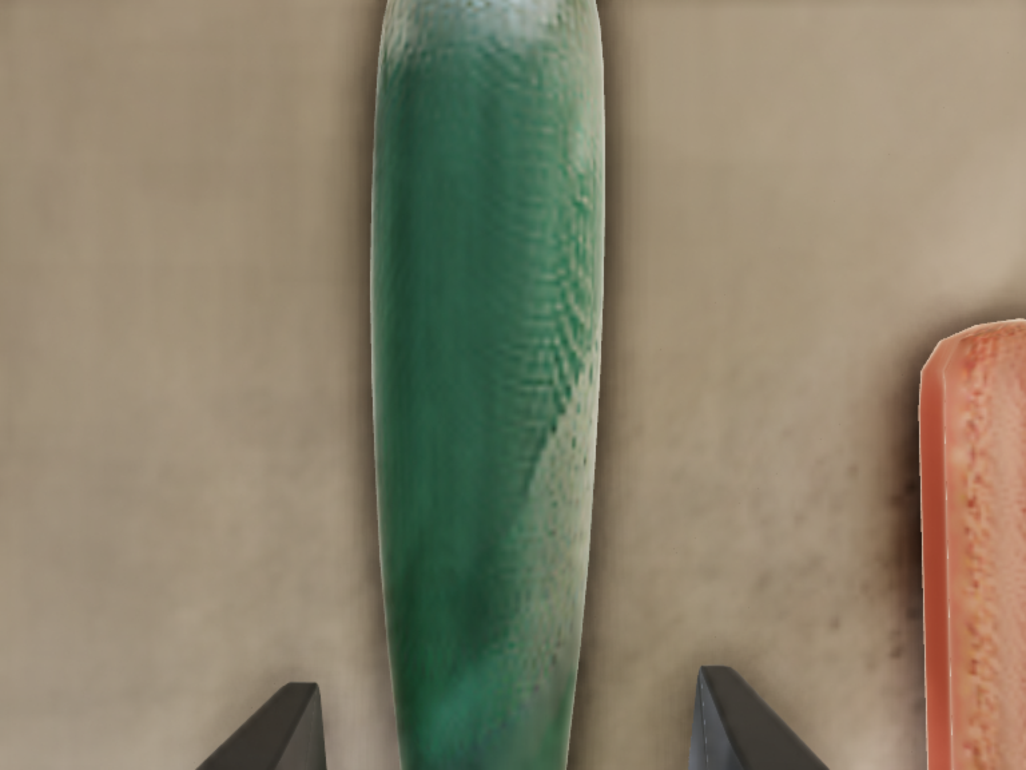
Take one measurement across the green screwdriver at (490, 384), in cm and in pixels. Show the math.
True size ≈ 2.1 cm
Endpoints: (372, 384), (599, 384)
Size in the image = 599 − 372 = 227 px
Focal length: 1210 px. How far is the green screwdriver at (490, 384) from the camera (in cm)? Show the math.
Depth = focal length × true size / size in the image = 1210 × 2.1 / 227 = 11.2 cm
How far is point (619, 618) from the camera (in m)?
0.125
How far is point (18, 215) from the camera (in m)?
0.125
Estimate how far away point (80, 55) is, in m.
0.125
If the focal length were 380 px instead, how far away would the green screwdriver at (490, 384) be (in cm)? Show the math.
Depth = focal length × true size / size in the image = 380 × 2.1 / 227 = 3.5 cm
